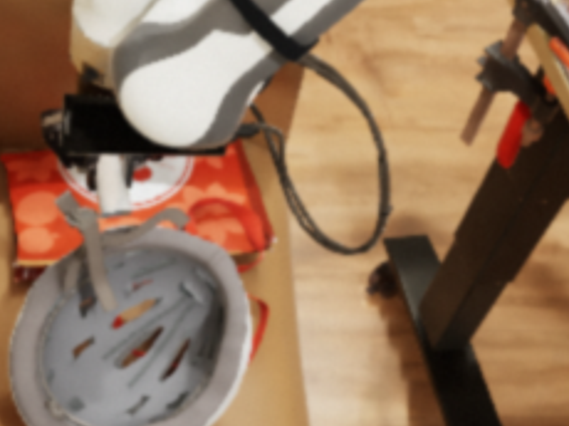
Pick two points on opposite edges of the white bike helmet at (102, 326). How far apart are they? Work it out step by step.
True span ≈ 21.6 cm
Edges: (24, 301), (244, 372)
Span in pixels = √((244 − 24)² + (372 − 301)²) = 231 px
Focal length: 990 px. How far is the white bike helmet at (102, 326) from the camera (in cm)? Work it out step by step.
Distance from the camera = focal length × true span / span in pixels = 990 × 21.6 / 231 = 92.6 cm
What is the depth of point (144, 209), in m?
1.155
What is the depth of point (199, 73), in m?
0.629
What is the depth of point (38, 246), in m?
1.092
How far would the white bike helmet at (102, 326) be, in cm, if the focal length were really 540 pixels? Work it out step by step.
Distance from the camera = focal length × true span / span in pixels = 540 × 21.6 / 231 = 50.5 cm
